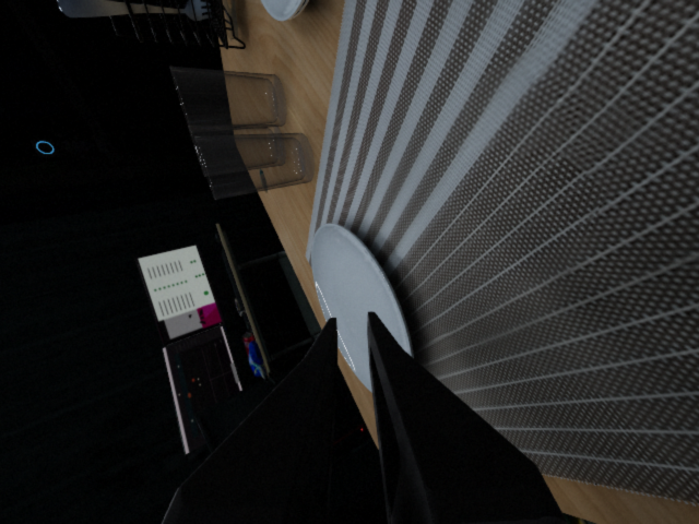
Which sits closer to the camera, the clear glass at (271, 168) or the black wire cutlery basket at (226, 21), in this frame? Answer: the clear glass
Find the depth of the point at (566, 64). In centimetres, please. Answer: approx. 8.3 centimetres
For this image, is the camera closer to the point at (607, 85) or not, when compared with the point at (439, 314)? Answer yes or no. Answer: yes
What is the true 3D distance from the point at (526, 388) to the point at (623, 355) (centimetres)? Answer: approx. 5.2 centimetres
Quick one: depth of the point at (526, 388) (centimetres)? Answer: approx. 13.2 centimetres
